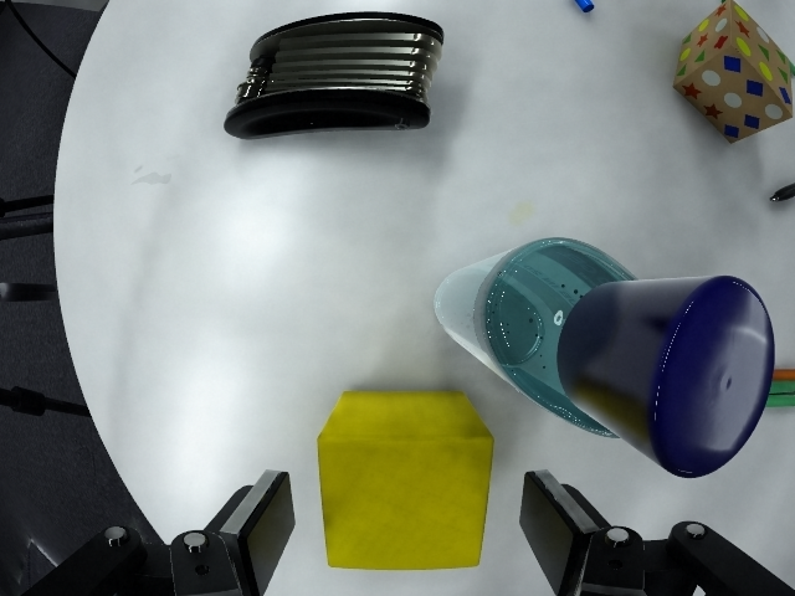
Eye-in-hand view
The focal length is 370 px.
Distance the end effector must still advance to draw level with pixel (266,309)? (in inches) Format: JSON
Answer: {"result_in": 1.4}
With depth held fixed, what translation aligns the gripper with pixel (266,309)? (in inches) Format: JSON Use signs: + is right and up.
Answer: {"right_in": -2.2, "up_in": 2.3}
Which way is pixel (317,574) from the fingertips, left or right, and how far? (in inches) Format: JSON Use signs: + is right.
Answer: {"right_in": -1.7}
